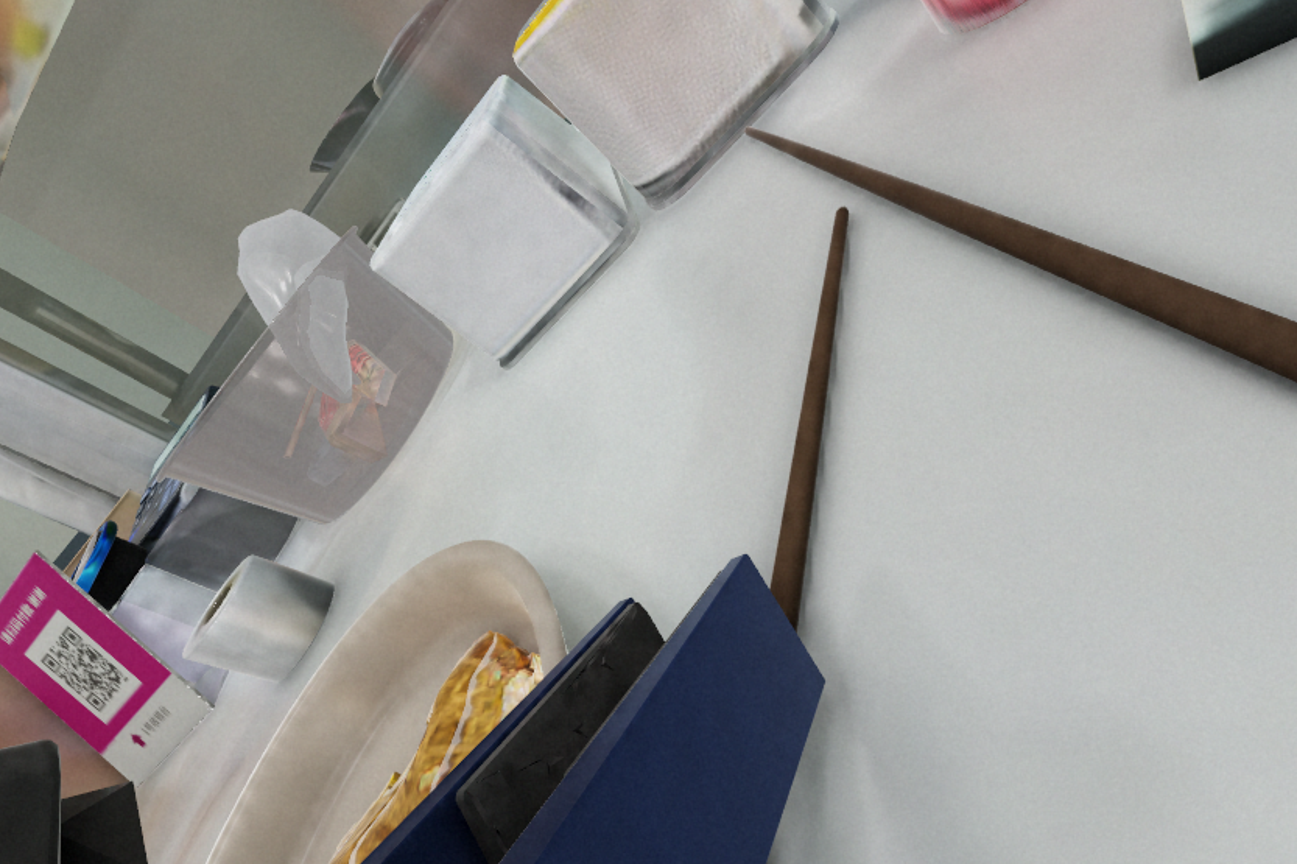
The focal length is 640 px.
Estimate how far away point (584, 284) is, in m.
0.345
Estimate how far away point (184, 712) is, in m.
0.448
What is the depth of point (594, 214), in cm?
32.7
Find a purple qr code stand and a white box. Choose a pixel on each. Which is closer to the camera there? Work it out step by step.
Purple qr code stand: at (137, 713), depth ≈ 45.6 cm
White box: at (556, 193), depth ≈ 31.9 cm
Depths: 31.9 < 45.6
Closer to the camera: white box
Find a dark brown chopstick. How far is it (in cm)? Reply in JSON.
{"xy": [1219, 319], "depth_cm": 9.9}
